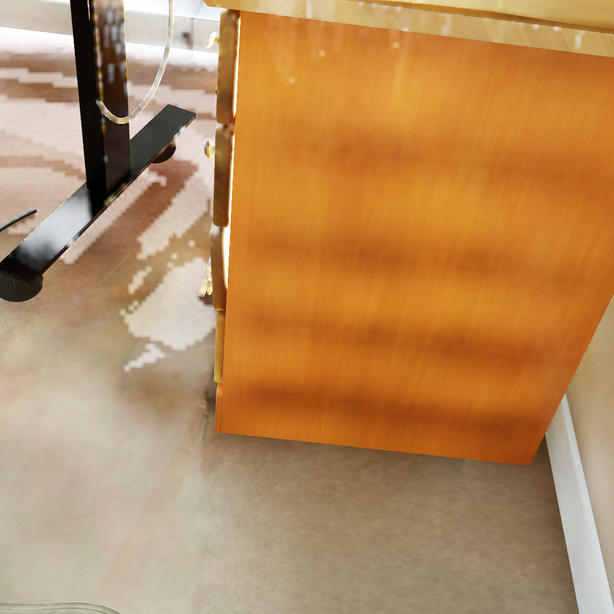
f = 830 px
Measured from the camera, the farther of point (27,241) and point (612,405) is point (27,241).
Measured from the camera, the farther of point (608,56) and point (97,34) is point (97,34).
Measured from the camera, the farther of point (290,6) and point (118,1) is point (118,1).
